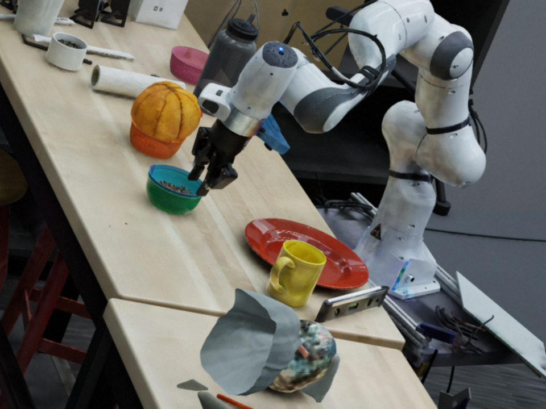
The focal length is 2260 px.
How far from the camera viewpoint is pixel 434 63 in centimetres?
447.6

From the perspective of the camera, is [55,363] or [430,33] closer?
[430,33]

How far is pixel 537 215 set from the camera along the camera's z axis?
5596 millimetres

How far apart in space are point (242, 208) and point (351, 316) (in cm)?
39.4

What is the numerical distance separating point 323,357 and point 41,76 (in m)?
1.219

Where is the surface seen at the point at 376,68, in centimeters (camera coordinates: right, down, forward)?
(19.7, -25.9, 430.2)

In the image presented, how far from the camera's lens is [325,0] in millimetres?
6169

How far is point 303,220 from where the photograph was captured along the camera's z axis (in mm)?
4611

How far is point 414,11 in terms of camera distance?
4401mm

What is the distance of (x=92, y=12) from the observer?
5.129 meters

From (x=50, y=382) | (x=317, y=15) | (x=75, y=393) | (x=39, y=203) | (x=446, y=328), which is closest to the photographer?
(x=75, y=393)

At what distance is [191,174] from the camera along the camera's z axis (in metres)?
4.358

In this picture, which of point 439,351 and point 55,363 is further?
point 55,363

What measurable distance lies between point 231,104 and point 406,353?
2.585 feet

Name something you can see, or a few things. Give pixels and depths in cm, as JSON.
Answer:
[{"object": "yellow mug", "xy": [290, 286], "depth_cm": 419.6}, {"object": "white plant pot", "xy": [71, 49], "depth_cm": 483.5}]

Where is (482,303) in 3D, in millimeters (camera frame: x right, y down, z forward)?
(454, 214, 4902)

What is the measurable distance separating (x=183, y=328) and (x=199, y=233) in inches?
16.49

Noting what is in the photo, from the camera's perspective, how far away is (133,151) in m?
4.604
